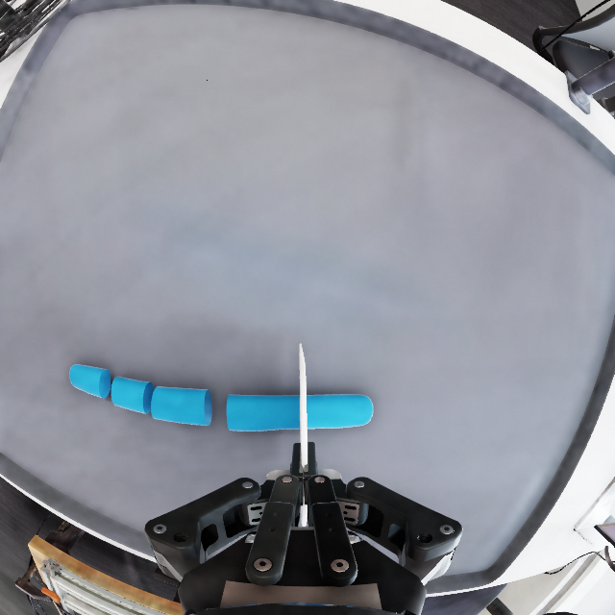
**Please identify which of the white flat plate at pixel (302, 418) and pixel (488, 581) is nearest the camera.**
The white flat plate at pixel (302, 418).

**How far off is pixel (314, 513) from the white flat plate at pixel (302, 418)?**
Approx. 5.6 cm.

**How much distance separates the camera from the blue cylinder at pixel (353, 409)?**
Approx. 23.6 cm.

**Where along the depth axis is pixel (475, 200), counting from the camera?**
Approx. 24.2 cm.

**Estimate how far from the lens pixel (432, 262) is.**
Approx. 24.7 cm.

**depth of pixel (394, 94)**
Approx. 22.8 cm.

